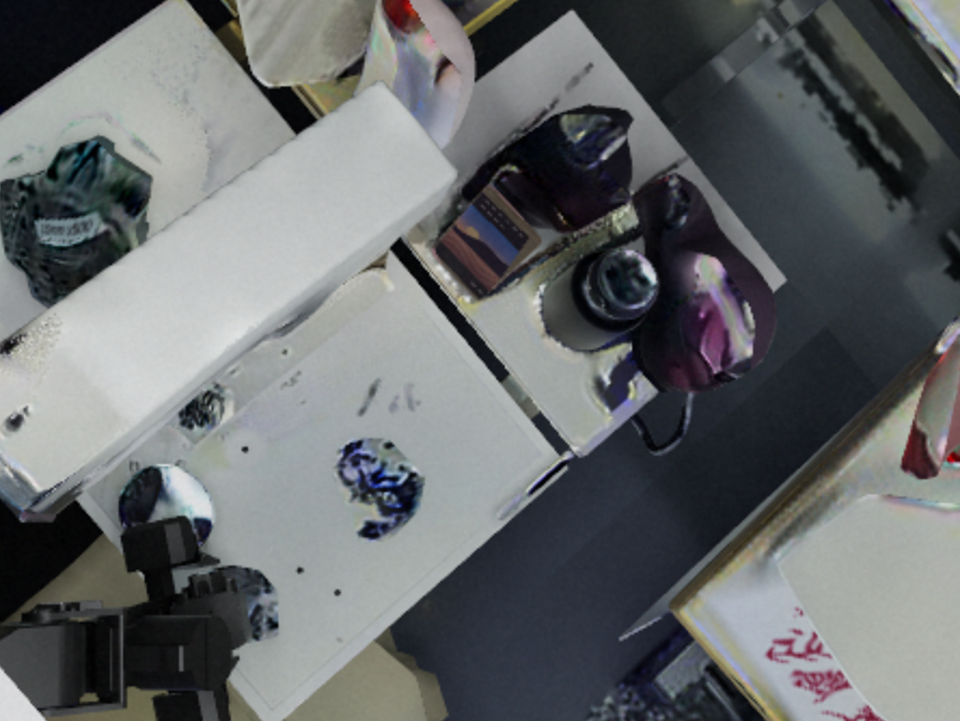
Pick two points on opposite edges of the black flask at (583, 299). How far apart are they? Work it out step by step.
True size ≈ 7.9 cm
Edges: (563, 272), (612, 338)
Size in the image = √((612 - 563)² + (338 - 272)²) = 82 px
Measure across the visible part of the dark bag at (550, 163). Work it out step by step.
True size ≈ 10.0 cm
Edges: (530, 130), (587, 224)
Size in the image = √((587 - 530)² + (224 - 130)²) = 110 px
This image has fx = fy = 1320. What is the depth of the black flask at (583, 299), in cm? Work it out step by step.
Depth = focal length · true size / size in the image = 1320 · 7.9 / 82 = 127.2 cm
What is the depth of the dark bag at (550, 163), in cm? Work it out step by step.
Depth = focal length · true size / size in the image = 1320 · 10.0 / 110 = 120.0 cm
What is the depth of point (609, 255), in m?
1.198
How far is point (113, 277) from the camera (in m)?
0.874
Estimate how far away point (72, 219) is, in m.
1.225
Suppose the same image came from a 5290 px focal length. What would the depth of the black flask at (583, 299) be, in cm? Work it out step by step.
Depth = focal length · true size / size in the image = 5290 · 7.9 / 82 = 509.6 cm
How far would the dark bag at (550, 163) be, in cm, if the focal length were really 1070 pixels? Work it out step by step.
Depth = focal length · true size / size in the image = 1070 · 10.0 / 110 = 97.3 cm
